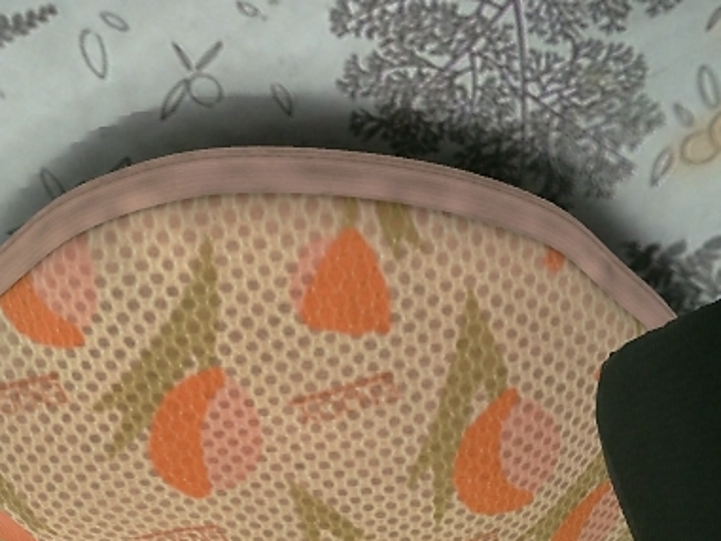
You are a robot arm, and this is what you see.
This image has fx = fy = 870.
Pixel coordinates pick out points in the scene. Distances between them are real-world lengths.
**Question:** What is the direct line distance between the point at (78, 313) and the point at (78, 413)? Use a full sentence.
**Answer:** From the point at (78, 313) to the point at (78, 413) it is 2.5cm.

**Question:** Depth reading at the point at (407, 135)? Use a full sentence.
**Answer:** The camera sees the point at (407, 135) at a depth of 17.6cm.

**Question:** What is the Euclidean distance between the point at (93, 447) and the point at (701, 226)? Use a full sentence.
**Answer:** The distance of the point at (93, 447) from the point at (701, 226) is about 14.1cm.

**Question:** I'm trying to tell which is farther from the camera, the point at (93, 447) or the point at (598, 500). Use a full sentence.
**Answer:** Between the point at (93, 447) and the point at (598, 500), the one lying at greater depth is the point at (598, 500).

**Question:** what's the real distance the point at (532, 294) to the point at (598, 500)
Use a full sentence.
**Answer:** The direct distance between the point at (532, 294) and the point at (598, 500) works out to 7.4cm.

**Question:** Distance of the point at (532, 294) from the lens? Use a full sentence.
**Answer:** Relative to the camera, the point at (532, 294) sits at a depth of 17.3cm.

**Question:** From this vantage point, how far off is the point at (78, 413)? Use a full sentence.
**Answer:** The z-distance from the camera to the point at (78, 413) is 18.1cm.

